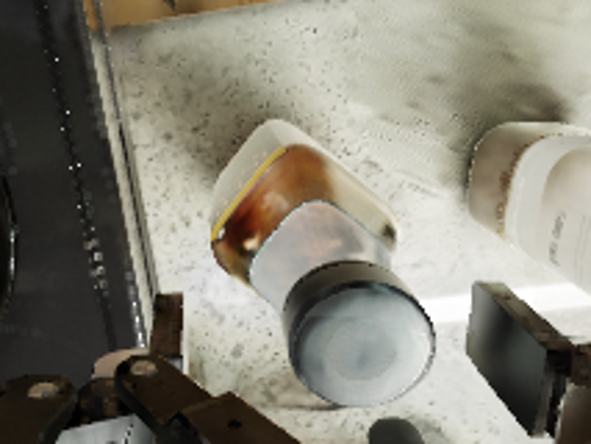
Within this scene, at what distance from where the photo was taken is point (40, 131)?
293 mm

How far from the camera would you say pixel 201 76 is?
13.63 inches

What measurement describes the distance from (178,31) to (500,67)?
179 millimetres

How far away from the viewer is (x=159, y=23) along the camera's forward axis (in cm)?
34.2

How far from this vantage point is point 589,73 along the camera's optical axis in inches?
14.81

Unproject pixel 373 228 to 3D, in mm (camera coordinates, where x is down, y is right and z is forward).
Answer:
(3, 26, 229)

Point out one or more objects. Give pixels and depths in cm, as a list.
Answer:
- brown syrup bottle (259, 223): 23.0 cm

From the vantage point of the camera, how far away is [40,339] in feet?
1.054

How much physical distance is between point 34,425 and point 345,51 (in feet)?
0.976

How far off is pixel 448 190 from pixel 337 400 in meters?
0.239

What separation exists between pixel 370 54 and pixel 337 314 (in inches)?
9.03

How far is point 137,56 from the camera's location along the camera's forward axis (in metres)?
0.339

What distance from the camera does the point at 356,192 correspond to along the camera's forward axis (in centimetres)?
24.3

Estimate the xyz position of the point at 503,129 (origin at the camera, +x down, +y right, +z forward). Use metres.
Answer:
(-0.049, 0.109, 0.363)

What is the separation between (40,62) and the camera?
0.285m
